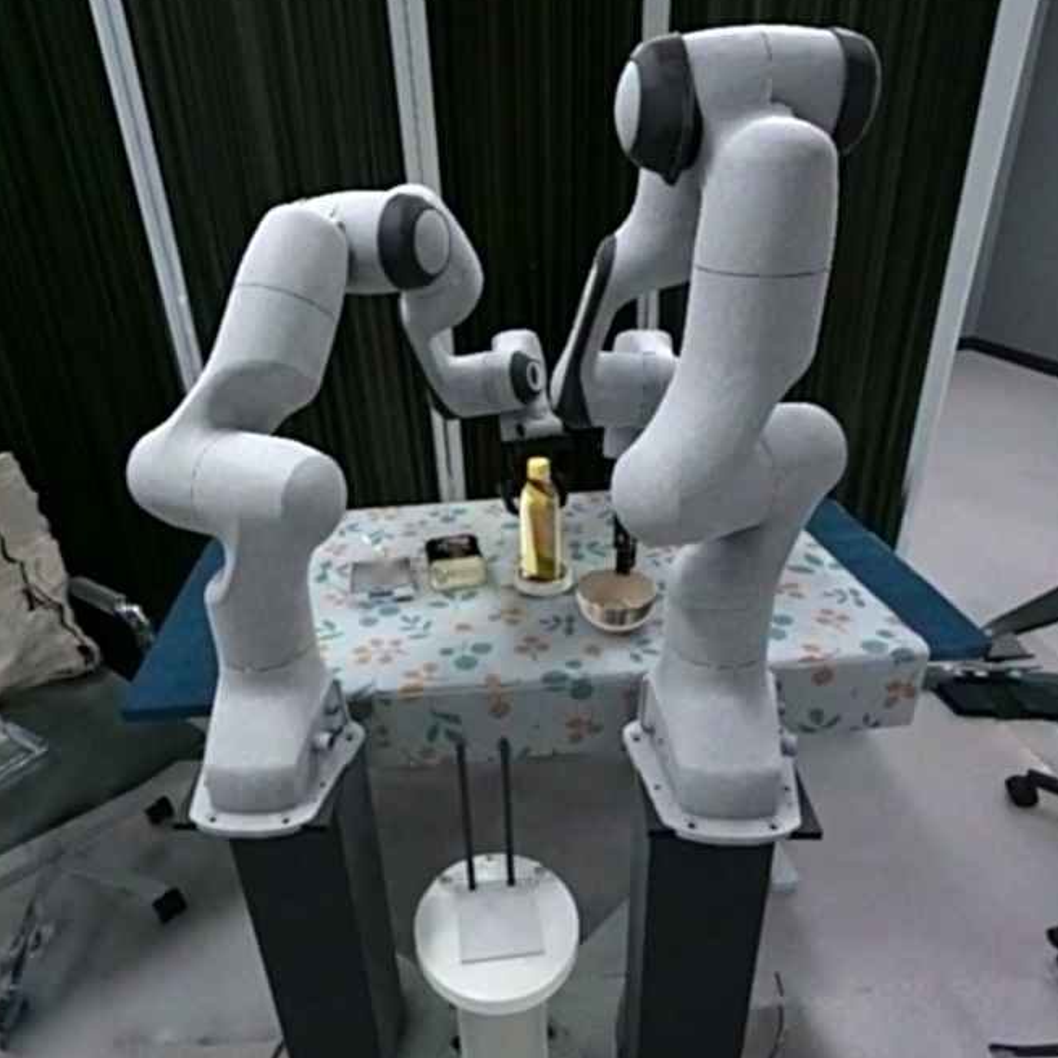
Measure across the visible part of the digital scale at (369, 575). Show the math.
Real size ≈ 10.2 cm
Edge pixels: (348, 585), (411, 578)
Apparent size = √((411 − 348)² + (585 − 578)²) = 63 px
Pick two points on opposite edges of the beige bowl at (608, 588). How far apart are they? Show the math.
Real size ≈ 10.7 cm
Edge pixels: (578, 600), (655, 600)
Apparent size = 655 − 578 = 77 px
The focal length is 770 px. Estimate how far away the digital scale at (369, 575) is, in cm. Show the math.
Depth = focal length × real size ÷ apparent size = 770 × 10.2 ÷ 63 = 124.7 cm
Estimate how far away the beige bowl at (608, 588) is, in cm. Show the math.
Depth = focal length × real size ÷ apparent size = 770 × 10.7 ÷ 77 = 107.0 cm
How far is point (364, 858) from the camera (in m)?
1.018
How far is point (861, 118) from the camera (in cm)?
63.8
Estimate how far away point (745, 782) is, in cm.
75.5
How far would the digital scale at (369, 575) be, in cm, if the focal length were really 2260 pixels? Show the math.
Depth = focal length × real size ÷ apparent size = 2260 × 10.2 ÷ 63 = 365.9 cm
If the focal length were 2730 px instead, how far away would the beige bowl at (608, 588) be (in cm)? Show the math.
Depth = focal length × real size ÷ apparent size = 2730 × 10.7 ÷ 77 = 379.4 cm
